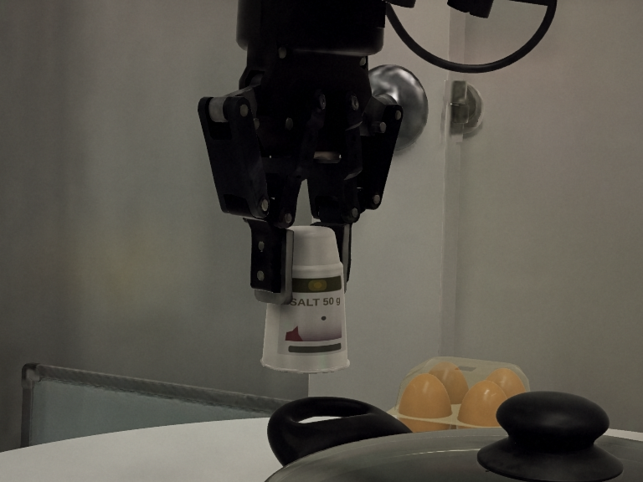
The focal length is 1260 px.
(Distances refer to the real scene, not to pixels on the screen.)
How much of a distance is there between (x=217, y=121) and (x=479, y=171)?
0.968 metres

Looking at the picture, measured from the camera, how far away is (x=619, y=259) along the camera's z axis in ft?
4.753

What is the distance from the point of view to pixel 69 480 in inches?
35.21

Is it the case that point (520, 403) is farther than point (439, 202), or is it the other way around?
point (439, 202)

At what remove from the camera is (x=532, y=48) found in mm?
696

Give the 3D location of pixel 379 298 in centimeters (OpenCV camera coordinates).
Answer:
(6.4, 6.3, 138.5)

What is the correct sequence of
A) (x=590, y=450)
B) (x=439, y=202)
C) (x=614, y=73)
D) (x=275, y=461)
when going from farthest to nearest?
(x=614, y=73)
(x=439, y=202)
(x=275, y=461)
(x=590, y=450)

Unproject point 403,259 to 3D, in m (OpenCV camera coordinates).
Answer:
(0.089, 0.020, 1.365)

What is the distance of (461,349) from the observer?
1.557 m

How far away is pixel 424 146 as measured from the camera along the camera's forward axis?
133.9 centimetres

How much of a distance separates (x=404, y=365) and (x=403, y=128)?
0.847 feet

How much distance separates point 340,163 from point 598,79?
2.866 feet

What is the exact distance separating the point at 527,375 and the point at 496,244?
16.2 centimetres

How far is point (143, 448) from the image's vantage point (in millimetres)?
978

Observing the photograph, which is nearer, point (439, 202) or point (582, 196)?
point (439, 202)

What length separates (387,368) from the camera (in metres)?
1.388

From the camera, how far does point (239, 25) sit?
0.615 metres

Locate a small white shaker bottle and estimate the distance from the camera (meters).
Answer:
(309,323), 0.622 meters
